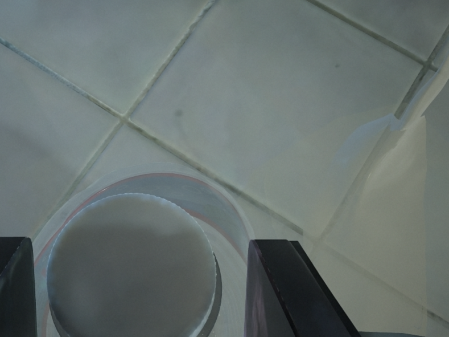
Q: How far is it, along the gripper's heading, from the fingertips to point 353,49? Answer in a sentence.
A: Counting only the direction the gripper points, point 353,49 is ahead of the jaw tips by 24.7 centimetres.
Q: What is the lateral distance, with direction, from the gripper tips to point 428,65? Answer in a sentence.
A: The left/right gap between the gripper fingers and point 428,65 measures 14.0 centimetres to the right.
Q: distance left right from fingers to point 353,49? Answer in a sentence.
A: The side-to-side move that centers the gripper on point 353,49 is 10.3 centimetres to the right.
Q: Tell me the distance from the viewpoint to point 428,65. Answer in a sentence.
A: Along the camera's viewing axis, point 428,65 is 33.7 centimetres out.
Q: Which direction along the image's vertical axis must the gripper shift to point at point 428,65? Answer in a sentence.
A: As shown by the wrist cam, the gripper reaches point 428,65 in aim by moving up.
